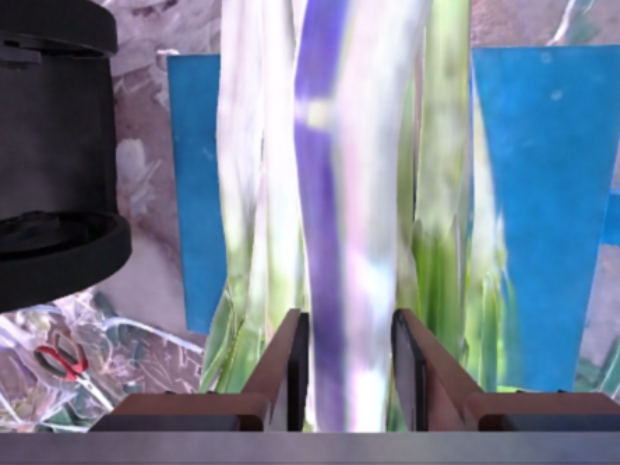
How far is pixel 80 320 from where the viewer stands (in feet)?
1.938

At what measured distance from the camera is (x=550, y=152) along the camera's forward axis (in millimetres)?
254

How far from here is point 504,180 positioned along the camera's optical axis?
273 mm

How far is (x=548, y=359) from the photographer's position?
1.064 feet

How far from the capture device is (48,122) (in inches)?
18.16

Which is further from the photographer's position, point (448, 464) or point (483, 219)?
point (483, 219)

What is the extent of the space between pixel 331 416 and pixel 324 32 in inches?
5.22

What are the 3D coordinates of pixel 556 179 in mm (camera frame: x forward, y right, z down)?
(261, 214, -49)

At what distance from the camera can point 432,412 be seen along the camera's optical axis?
89 mm

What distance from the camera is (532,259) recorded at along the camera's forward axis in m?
0.292

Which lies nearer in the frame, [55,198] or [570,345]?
[570,345]

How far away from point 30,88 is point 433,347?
0.593m

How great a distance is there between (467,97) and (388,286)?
11.7 cm

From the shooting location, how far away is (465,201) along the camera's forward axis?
20.7 cm

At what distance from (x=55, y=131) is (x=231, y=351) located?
40.9 centimetres

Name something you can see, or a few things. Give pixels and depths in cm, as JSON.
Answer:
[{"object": "red handled scissors", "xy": [57, 353], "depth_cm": 63.2}]

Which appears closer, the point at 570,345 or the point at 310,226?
the point at 310,226

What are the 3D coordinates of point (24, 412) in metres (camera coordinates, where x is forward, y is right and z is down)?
(0.663, -0.468, 0.280)
